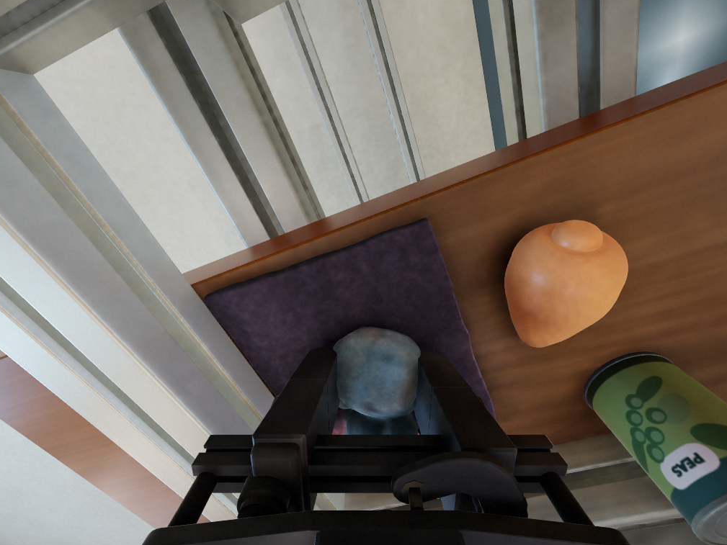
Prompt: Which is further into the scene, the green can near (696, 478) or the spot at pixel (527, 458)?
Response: I think the green can near (696, 478).

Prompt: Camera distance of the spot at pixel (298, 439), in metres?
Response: Roughly 0.069 metres from the viewpoint.

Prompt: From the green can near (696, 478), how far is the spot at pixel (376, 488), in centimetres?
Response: Just about 11.7 centimetres.

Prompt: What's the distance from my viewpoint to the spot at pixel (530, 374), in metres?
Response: I'd estimate 0.143 metres.

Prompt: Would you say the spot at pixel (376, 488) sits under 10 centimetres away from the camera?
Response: Yes.

